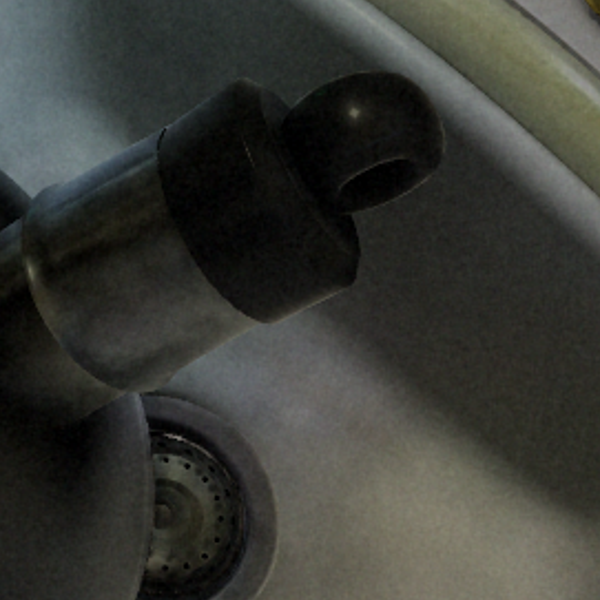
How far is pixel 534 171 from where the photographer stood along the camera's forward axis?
5.38 inches

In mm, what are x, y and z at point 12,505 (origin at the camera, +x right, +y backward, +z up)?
(-50, -79, -35)

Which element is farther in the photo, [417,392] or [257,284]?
[417,392]

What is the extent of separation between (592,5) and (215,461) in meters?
0.24

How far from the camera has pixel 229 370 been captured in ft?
0.83

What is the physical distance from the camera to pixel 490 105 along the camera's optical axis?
13.7 cm

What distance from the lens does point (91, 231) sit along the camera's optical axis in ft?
0.23

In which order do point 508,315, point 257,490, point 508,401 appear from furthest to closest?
point 257,490 > point 508,401 > point 508,315

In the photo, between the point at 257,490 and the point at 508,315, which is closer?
the point at 508,315

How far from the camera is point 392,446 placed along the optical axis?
0.25m

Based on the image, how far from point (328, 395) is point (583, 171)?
16.2cm

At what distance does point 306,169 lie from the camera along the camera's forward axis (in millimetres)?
69

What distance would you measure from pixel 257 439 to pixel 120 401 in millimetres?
134

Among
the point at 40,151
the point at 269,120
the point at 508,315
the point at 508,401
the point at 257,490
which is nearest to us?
the point at 269,120

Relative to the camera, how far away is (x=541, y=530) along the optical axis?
241 mm

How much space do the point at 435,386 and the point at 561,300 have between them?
0.278 feet

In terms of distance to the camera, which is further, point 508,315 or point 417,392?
point 417,392

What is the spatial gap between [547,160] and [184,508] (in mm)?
223

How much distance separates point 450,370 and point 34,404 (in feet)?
0.56

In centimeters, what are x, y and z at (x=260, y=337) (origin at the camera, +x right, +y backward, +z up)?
(-1.9, -26.0, -1.8)

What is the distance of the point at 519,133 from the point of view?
0.447 ft

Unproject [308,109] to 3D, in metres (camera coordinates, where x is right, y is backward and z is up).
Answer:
(0.001, -0.067, 0.025)

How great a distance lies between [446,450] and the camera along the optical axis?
24.8cm
